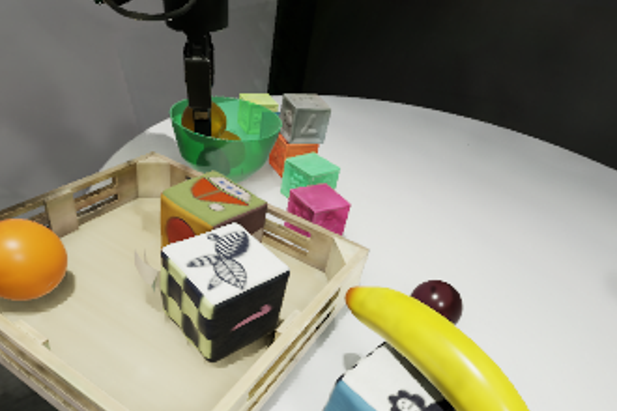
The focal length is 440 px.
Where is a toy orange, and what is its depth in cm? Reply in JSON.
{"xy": [6, 255], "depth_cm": 35.6}
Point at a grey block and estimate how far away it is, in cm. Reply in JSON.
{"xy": [315, 122], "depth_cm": 62.7}
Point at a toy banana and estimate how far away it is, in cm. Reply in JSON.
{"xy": [389, 320], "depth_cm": 29.9}
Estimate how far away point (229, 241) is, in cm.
37.5
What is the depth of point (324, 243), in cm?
47.1
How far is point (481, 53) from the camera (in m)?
1.121
